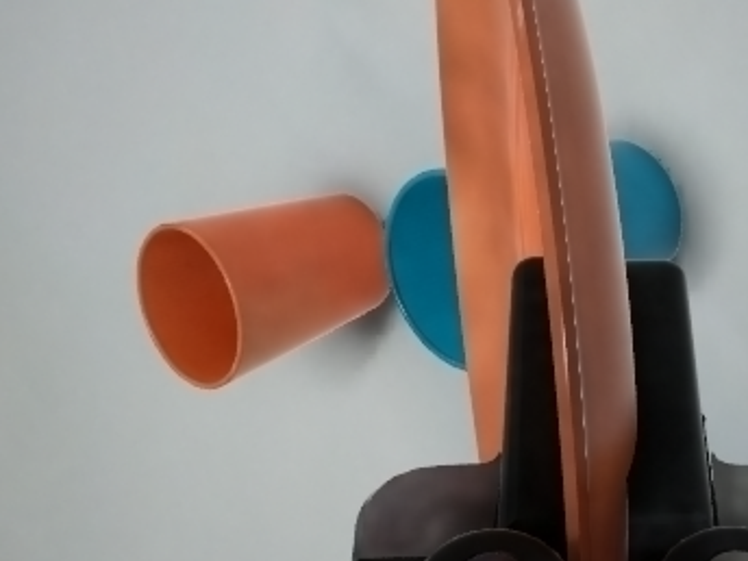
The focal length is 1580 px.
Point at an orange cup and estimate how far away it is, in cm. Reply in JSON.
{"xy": [257, 268], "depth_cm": 36.6}
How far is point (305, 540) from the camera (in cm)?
46.1
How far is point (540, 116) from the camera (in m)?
0.115
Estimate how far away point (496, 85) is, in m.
0.191
